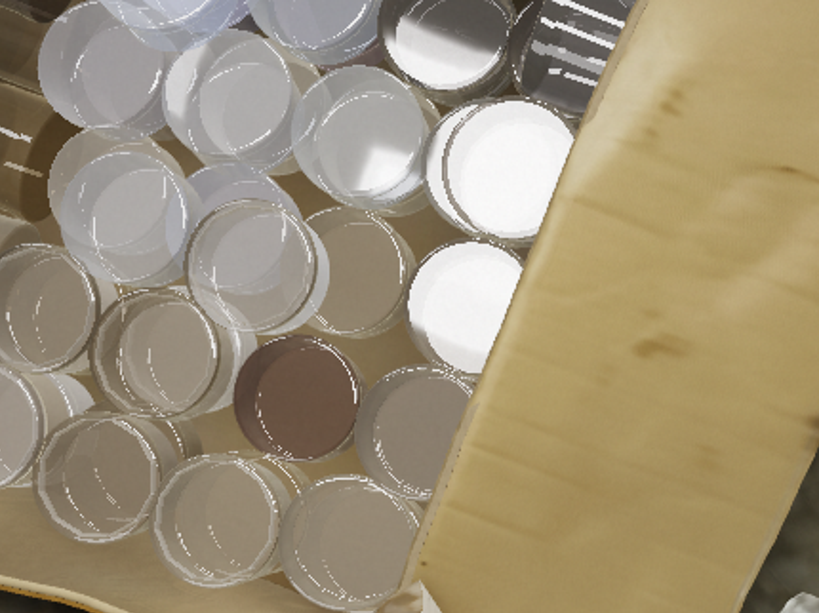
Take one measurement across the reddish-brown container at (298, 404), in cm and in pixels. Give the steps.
Physical size ≈ 9.3 cm
Edges: (282, 460), (314, 337)
Apparent size = sqrt((314 - 282)^2 + (460 - 337)^2) = 127 px
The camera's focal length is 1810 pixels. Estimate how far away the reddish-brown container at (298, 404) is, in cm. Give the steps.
Depth = focal length * physical size / apparent size = 1810 * 9.3 / 127 = 132.5 cm
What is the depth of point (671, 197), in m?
1.106
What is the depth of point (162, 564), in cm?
132.5
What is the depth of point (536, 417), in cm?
109.8
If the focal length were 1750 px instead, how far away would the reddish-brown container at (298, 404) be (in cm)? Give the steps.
Depth = focal length * physical size / apparent size = 1750 * 9.3 / 127 = 128.1 cm
